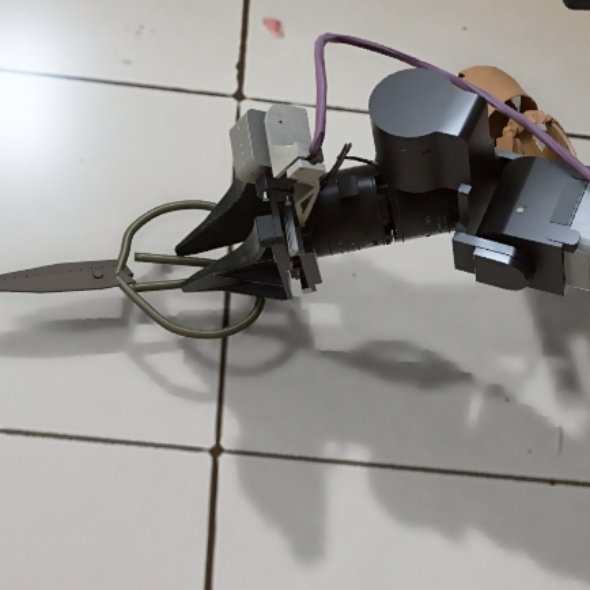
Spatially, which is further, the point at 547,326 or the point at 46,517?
the point at 547,326

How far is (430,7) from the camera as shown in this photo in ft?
4.105

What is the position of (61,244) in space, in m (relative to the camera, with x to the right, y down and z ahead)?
(-0.176, -0.039, 1.100)

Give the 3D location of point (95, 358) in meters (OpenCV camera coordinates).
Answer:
(-0.146, 0.046, 1.065)

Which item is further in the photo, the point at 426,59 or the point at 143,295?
the point at 426,59

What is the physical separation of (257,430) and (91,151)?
26.0 centimetres

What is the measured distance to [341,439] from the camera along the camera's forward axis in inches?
42.09

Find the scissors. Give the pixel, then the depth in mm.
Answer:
(31, 280), 1035 mm

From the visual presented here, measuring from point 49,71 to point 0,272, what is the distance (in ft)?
0.600

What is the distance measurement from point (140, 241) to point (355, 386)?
0.198 metres

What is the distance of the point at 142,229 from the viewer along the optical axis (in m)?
1.116

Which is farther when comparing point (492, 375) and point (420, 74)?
point (492, 375)

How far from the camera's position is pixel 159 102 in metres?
1.167

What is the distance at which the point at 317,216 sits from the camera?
0.983m

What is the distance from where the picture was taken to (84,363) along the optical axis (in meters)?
1.062

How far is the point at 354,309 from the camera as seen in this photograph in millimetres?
1116

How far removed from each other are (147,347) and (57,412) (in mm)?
83

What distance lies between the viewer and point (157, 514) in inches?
40.24
